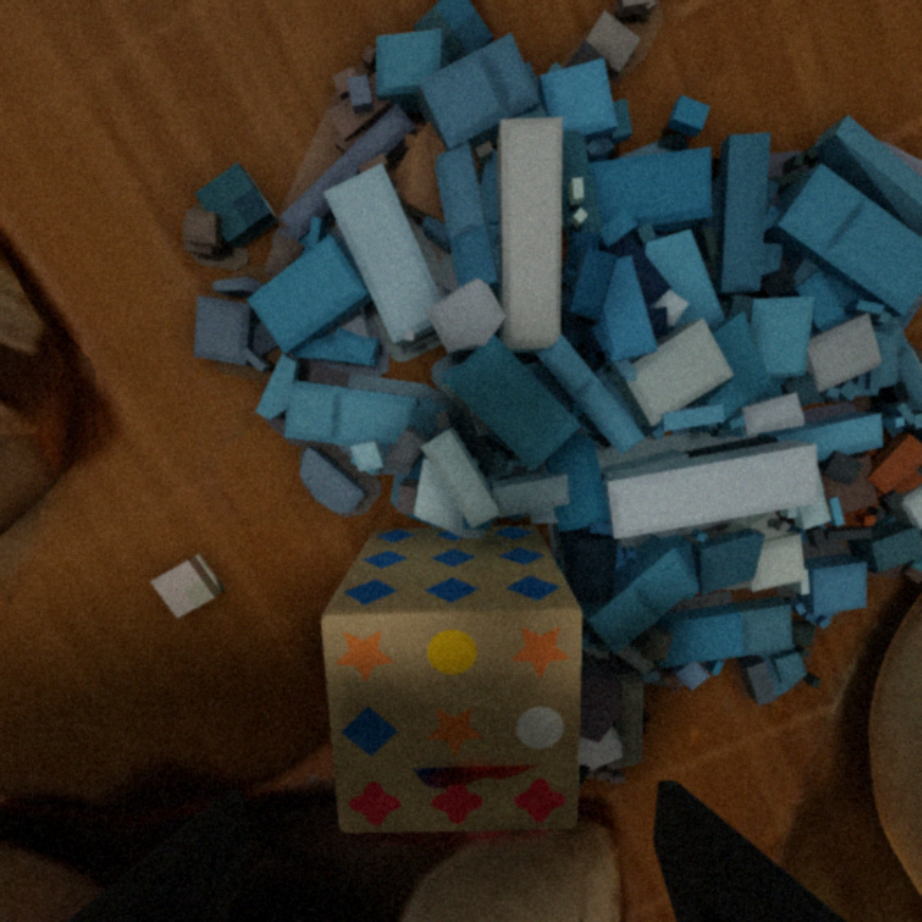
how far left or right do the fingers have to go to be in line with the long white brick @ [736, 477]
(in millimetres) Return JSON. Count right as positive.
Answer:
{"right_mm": 79}
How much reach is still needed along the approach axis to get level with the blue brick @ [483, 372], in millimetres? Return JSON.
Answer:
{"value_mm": 44}
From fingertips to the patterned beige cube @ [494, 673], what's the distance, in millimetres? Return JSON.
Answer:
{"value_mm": 25}
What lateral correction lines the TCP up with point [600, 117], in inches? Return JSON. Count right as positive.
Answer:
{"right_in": 1.5}
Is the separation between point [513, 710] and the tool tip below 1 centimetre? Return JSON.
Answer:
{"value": false}
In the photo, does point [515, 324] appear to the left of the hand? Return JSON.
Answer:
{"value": false}
